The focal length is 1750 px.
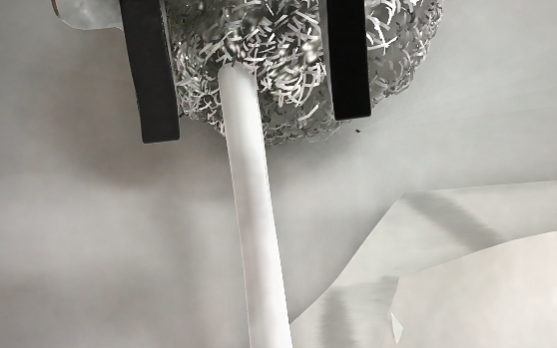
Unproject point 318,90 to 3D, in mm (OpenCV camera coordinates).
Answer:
(9, -18, 373)

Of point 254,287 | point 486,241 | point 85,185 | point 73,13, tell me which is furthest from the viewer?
point 85,185

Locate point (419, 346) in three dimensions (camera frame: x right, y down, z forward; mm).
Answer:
(28, 34, 340)

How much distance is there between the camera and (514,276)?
348 mm

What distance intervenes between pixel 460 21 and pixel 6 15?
115mm

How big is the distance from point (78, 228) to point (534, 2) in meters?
0.13

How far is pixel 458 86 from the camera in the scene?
409 millimetres

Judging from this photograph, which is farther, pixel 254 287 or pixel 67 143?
pixel 67 143

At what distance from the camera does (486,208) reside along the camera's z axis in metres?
0.37

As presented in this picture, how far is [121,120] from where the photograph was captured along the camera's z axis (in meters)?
0.41

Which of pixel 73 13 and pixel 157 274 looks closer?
pixel 73 13

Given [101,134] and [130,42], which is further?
[101,134]

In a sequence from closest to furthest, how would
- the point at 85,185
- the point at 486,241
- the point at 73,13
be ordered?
the point at 73,13 < the point at 486,241 < the point at 85,185

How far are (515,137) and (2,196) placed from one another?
11.6cm

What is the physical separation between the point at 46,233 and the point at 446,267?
0.09m

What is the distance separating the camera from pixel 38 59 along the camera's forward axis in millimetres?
430

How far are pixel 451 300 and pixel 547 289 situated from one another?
0.02 m

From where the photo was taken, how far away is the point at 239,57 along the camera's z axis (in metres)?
0.37

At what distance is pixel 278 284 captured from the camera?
336 millimetres

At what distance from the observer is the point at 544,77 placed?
409mm

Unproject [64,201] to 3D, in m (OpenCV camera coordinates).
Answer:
(-0.048, 0.006, 0.389)

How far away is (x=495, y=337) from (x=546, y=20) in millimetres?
116

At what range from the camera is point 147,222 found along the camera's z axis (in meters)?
0.38
